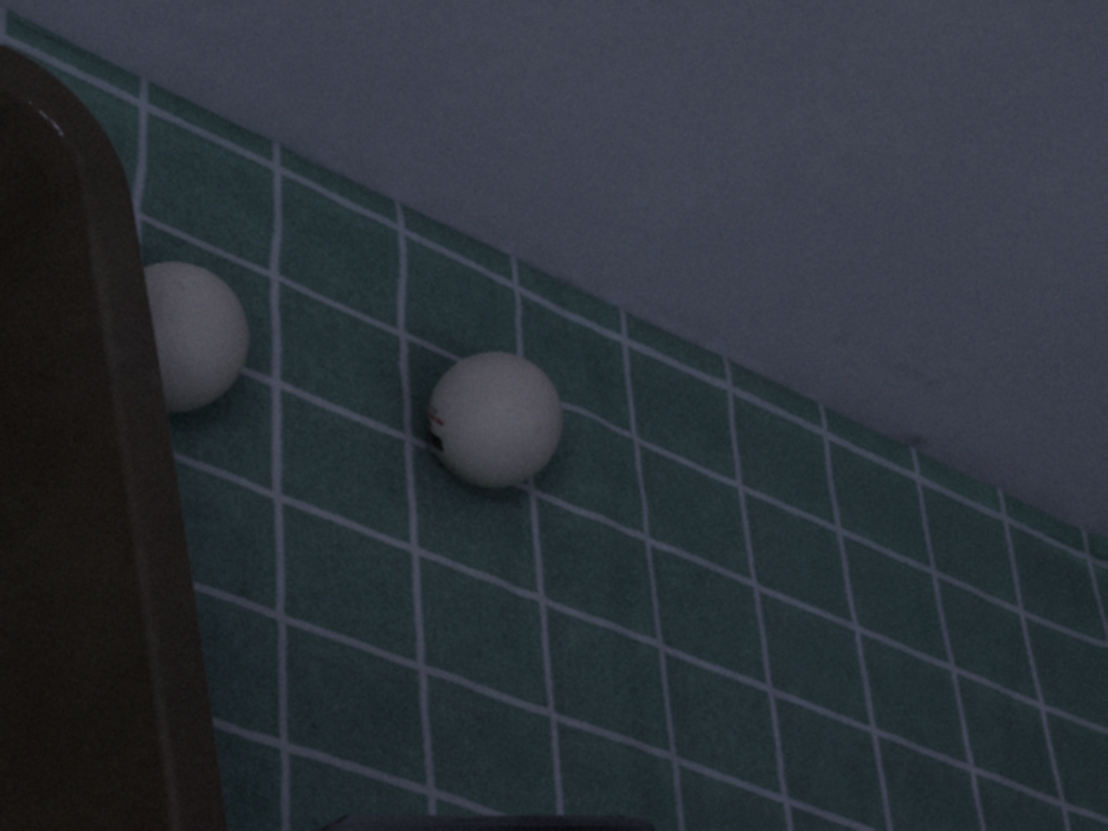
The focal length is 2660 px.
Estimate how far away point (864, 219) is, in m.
0.88
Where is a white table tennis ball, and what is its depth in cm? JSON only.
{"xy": [499, 402], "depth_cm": 76.8}
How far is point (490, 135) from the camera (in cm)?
82.7
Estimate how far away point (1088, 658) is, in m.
0.99
